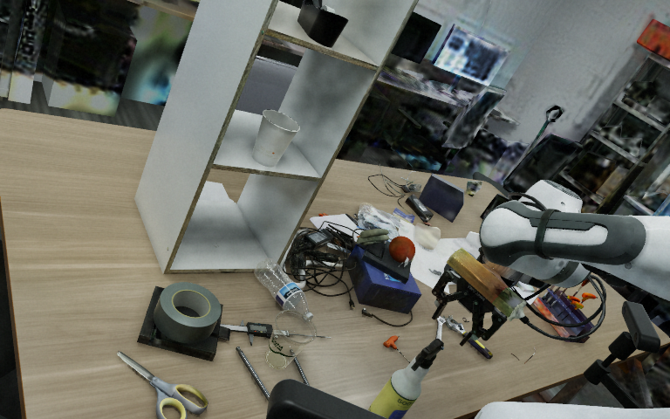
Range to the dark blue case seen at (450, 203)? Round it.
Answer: About 2.3 m.
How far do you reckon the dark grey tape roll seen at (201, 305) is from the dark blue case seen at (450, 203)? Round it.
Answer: Around 1.4 m, point to point.
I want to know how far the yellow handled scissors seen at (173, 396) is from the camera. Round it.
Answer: Somewhere near 0.9 m.
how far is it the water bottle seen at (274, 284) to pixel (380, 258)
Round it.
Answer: Around 0.4 m.
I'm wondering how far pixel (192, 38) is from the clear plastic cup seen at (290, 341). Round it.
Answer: That's roughly 0.7 m.
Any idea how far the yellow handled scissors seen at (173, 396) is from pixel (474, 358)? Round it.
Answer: Around 0.9 m.
